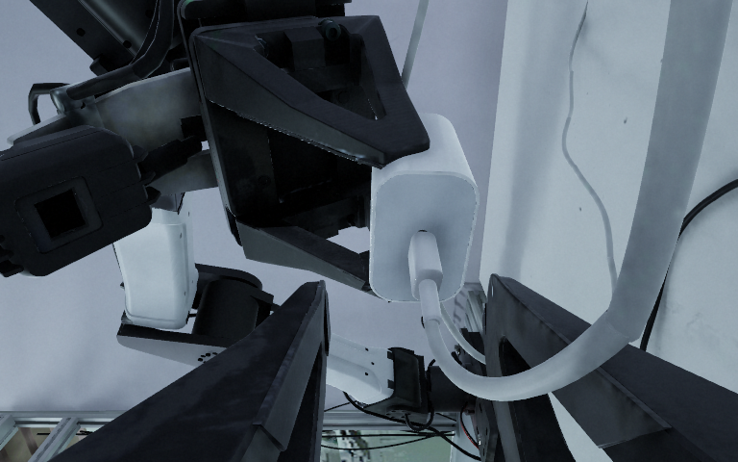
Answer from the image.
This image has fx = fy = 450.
**Question:** What's the distance to the black cable at pixel (731,184) from the camera position?
(a) 324 millimeters (b) 502 millimeters (c) 209 millimeters (d) 777 millimeters
**Answer:** c

**Question:** What's the distance to the long white cable at pixel (660,209) from the camera position?
(a) 6 millimeters (b) 30 millimeters (c) 3 millimeters (d) 14 millimeters
**Answer:** b

**Question:** What's the distance to point (44,141) from the camera position?
(a) 76 millimeters (b) 137 millimeters
**Answer:** b

**Question:** What's the distance to point (594,165) from the camera position?
(a) 355 millimeters (b) 180 millimeters
**Answer:** a

**Question:** What's the distance to point (546,8) from the camera position?
(a) 452 millimeters (b) 223 millimeters (c) 110 millimeters
**Answer:** a

**Question:** What's the distance to point (448,422) from the camera position?
(a) 911 millimeters (b) 2990 millimeters (c) 1650 millimeters (d) 503 millimeters
**Answer:** a

**Question:** Guess how far point (40,70) is from the lens.
(a) 396 millimeters (b) 636 millimeters
**Answer:** b

**Question:** Distance of point (154,109) from the lens?
(a) 356 millimeters (b) 84 millimeters (c) 173 millimeters
**Answer:** c

